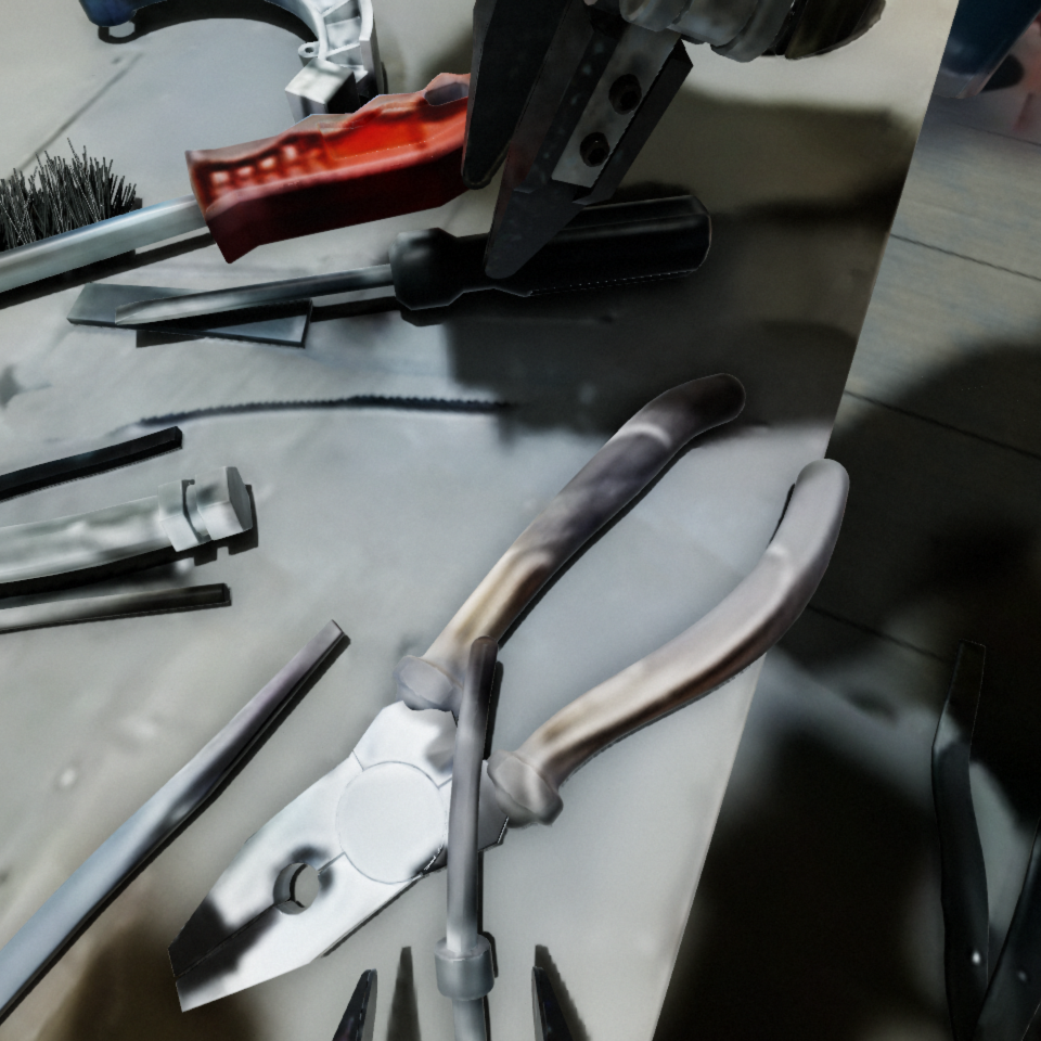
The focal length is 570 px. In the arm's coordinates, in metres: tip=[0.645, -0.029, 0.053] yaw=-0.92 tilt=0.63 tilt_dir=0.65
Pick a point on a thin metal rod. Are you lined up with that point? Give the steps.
Thin metal rod: at (467, 989)
Where the gripper would land if lowered straight down: (456, 949)
Gap right in the picture ≈ 0.002 m
Gap up in the picture ≈ -0.005 m
Picture right, in the arm's axes = (cos(yaw), sin(yaw)) = (cos(-0.92), sin(-0.92)) = (0.606, -0.796)
Picture up, in the arm's axes = (-sin(yaw), cos(yaw)) = (0.796, 0.606)
Move = gap right × picture right + gap up × picture up = 0.002 × (0.606, -0.796) + (-0.005) × (0.796, 0.606) = (-0.003, -0.005) m
New position = tip + move = (0.645, -0.029) + (-0.003, -0.005) = (0.642, -0.034) m
Distance to move = √((-0.003)² + (-0.005)²) = 0.006 m
Lined up (within 0.02 m)? 0.006 < 0.02, so yes
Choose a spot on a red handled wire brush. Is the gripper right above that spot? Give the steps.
Red handled wire brush: at (279, 198)
Where the gripper would land if lowered straight down: (456, 949)
Gap right in the picture ≈ -0.053 m
Gap up in the picture ≈ 0.186 m
Picture right, in the arm's axes = (cos(yaw), sin(yaw)) = (cos(-0.92), sin(-0.92)) = (0.606, -0.796)
Picture up, in the arm's axes = (-sin(yaw), cos(yaw)) = (0.796, 0.606)
Move = gap right × picture right + gap up × picture up = -0.053 × (0.606, -0.796) + 0.186 × (0.796, 0.606) = (0.116, 0.155) m
New position = tip + move = (0.645, -0.029) + (0.116, 0.155) = (0.761, 0.126) m
Distance to move = √(0.116² + 0.155²) = 0.194 m
Lined up (within 0.02 m)? 0.194 ≥ 0.02, so no
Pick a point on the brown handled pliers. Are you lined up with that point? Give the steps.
Brown handled pliers: at (398, 785)
Where the gripper would land if lowered straight down: (456, 949)
Gap right in the picture ≈ -0.012 m
Gap up in the picture ≈ 0.028 m
Picture right, in the arm's axes = (cos(yaw), sin(yaw)) = (cos(-0.92), sin(-0.92)) = (0.606, -0.796)
Picture up, in the arm's axes = (-sin(yaw), cos(yaw)) = (0.796, 0.606)
Move = gap right × picture right + gap up × picture up = -0.012 × (0.606, -0.796) + 0.028 × (0.796, 0.606) = (0.015, 0.027) m
New position = tip + move = (0.645, -0.029) + (0.015, 0.027) = (0.660, -0.002) m
Distance to move = √(0.015² + 0.027²) = 0.031 m
Lined up (within 0.02 m)? 0.031 ≥ 0.02, so no
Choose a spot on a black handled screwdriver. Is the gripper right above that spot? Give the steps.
Black handled screwdriver: at (657, 255)
Where the gripper would land if lowered straight down: (456, 949)
Gap right in the picture ≈ 0.057 m
Gap up in the picture ≈ 0.166 m
Picture right, in the arm's axes = (cos(yaw), sin(yaw)) = (cos(-0.92), sin(-0.92)) = (0.606, -0.796)
Picture up, in the arm's axes = (-sin(yaw), cos(yaw)) = (0.796, 0.606)
Move = gap right × picture right + gap up × picture up = 0.057 × (0.606, -0.796) + 0.166 × (0.796, 0.606) = (0.167, 0.055) m
New position = tip + move = (0.645, -0.029) + (0.167, 0.055) = (0.812, 0.026) m
Distance to move = √(0.167² + 0.055²) = 0.176 m
Lined up (within 0.02 m)? 0.176 ≥ 0.02, so no
